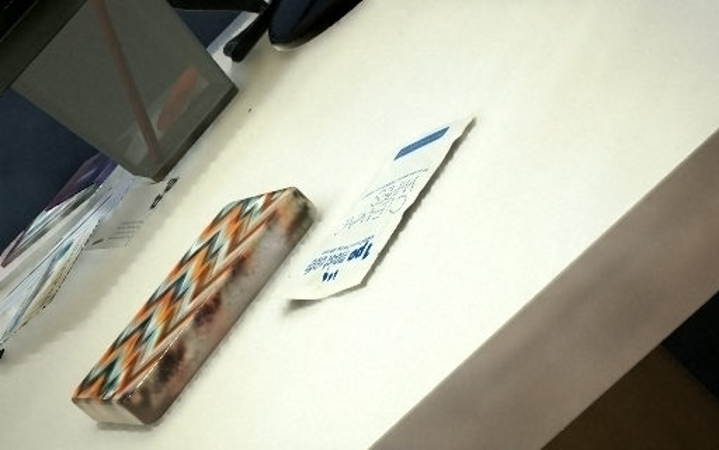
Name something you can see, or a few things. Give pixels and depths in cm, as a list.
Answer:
- zigzag patterned container (273, 228): 67.5 cm
- white sachet (358, 249): 60.6 cm

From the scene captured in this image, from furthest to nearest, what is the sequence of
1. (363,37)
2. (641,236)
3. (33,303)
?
(33,303), (363,37), (641,236)

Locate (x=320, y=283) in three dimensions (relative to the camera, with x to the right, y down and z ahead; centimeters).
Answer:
(-1.3, 2.0, 61.3)

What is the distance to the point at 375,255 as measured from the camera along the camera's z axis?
0.590 meters

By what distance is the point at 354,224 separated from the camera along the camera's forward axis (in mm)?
628

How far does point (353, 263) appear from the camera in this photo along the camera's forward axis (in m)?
0.602

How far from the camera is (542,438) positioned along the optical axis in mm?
485

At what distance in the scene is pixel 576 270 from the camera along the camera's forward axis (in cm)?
47.0

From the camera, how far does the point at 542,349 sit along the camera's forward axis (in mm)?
477

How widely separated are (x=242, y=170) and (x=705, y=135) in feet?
1.359

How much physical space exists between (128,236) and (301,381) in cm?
39.3

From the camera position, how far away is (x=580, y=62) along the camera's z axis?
0.577 m

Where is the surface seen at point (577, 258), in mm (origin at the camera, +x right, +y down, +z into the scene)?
(56, 9, 469)

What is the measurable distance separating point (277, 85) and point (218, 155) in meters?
0.049

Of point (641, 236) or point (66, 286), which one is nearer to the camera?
point (641, 236)

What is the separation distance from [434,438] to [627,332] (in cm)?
5.8

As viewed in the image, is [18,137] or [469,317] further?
[18,137]

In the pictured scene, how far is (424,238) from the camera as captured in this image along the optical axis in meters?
0.571
